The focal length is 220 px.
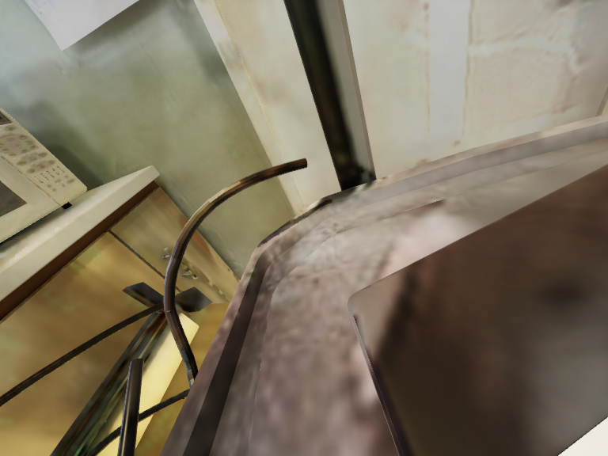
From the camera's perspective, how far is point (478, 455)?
0.138 feet

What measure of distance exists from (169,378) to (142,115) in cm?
70.1

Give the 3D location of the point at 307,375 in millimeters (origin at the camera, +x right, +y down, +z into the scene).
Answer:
(2, 64, 95)

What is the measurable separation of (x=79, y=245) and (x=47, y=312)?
0.159 m

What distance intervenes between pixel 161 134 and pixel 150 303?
0.577m

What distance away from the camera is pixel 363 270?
4.89 inches

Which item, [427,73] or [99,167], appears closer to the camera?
[427,73]

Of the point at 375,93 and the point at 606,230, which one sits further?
the point at 375,93

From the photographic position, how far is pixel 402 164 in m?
0.688

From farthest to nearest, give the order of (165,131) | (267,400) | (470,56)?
(165,131) → (470,56) → (267,400)

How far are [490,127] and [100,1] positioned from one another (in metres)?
0.993

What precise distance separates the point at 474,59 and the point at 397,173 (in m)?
0.592

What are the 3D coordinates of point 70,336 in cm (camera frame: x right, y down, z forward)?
(-50.1, 23.1, 46.9)

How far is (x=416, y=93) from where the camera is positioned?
0.566 metres

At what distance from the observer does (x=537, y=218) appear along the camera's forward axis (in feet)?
0.241

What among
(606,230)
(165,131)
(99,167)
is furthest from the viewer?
(99,167)

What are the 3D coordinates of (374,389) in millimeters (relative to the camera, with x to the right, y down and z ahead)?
(27, 61, 83)

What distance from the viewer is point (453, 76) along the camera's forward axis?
0.540m

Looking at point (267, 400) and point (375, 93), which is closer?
point (267, 400)

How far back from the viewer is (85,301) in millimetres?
507

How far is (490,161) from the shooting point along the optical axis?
0.155 m

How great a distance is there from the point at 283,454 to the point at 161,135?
2.701 ft

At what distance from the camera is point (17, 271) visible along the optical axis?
406mm
